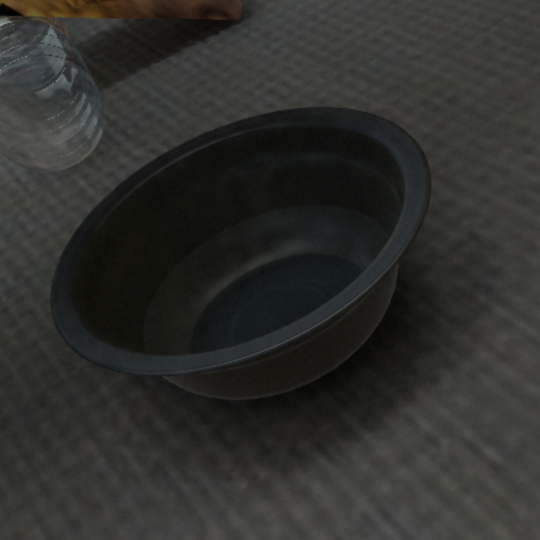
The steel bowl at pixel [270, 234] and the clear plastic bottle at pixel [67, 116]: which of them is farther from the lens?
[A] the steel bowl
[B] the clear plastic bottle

B

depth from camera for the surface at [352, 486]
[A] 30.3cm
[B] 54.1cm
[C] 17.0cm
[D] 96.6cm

A

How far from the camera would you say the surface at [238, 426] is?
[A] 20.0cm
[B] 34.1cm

B

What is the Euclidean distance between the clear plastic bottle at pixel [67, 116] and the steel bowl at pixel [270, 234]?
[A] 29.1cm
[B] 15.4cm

B

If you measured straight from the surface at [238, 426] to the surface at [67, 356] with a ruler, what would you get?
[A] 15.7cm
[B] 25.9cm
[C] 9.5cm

C

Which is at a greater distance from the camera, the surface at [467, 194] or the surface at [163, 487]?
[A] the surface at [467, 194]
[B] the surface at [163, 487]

A

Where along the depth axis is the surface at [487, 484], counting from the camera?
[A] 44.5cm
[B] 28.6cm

B

